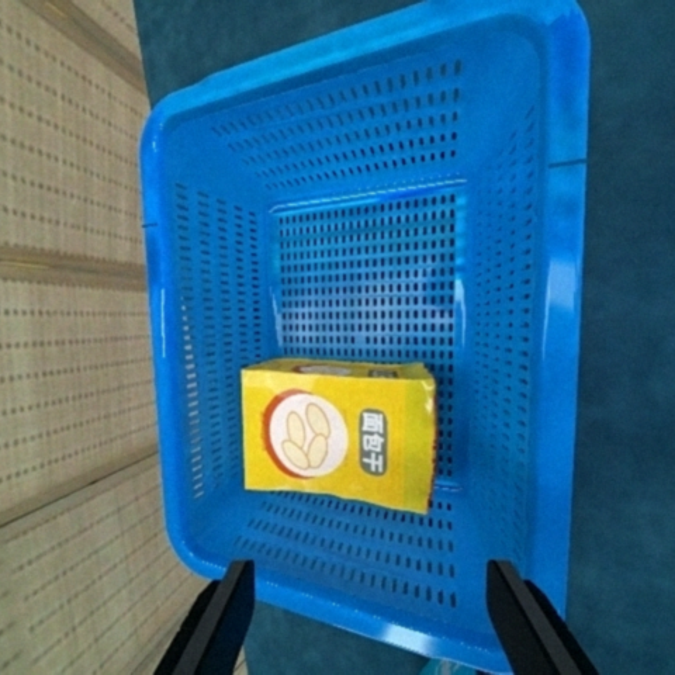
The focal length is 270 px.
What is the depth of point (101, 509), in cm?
67.7
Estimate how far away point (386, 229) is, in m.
0.245
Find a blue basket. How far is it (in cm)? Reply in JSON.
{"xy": [533, 58], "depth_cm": 12.9}
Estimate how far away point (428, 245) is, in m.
0.235
